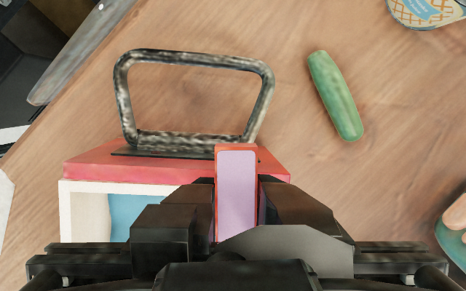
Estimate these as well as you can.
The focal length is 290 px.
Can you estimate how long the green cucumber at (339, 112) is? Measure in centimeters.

I'd say 7.2 centimeters.

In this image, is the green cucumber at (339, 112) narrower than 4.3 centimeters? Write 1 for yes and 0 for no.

1

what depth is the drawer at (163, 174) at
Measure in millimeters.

Approximately 143 millimeters.

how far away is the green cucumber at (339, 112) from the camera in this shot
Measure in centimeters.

Roughly 20.9 centimeters from the viewpoint.

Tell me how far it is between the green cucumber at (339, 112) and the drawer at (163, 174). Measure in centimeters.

Straight line: 13.5 centimeters.

